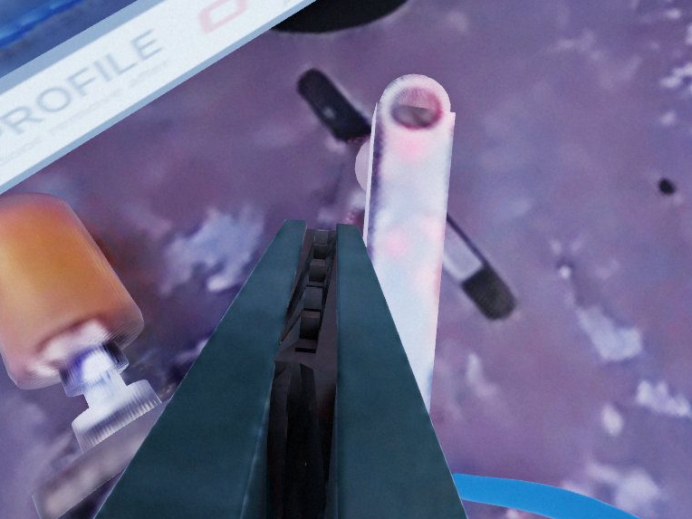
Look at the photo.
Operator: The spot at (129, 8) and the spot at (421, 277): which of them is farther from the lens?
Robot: Between the spot at (129, 8) and the spot at (421, 277), the object deeper in the scene is the spot at (129, 8).
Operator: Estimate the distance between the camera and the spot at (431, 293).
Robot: The camera sees the spot at (431, 293) at a depth of 76 millimeters.
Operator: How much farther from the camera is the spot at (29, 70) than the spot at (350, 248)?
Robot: The range offset of the spot at (29, 70) beyond the spot at (350, 248) is 30 millimeters.
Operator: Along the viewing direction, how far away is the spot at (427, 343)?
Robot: The spot at (427, 343) appears at a camera distance of 72 millimeters.
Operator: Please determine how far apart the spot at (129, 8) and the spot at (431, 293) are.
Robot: The spot at (431, 293) lies at a distance from the spot at (129, 8) of about 98 millimeters.
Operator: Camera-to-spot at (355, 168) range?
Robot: The distance between the lens and the spot at (355, 168) is 124 millimeters.
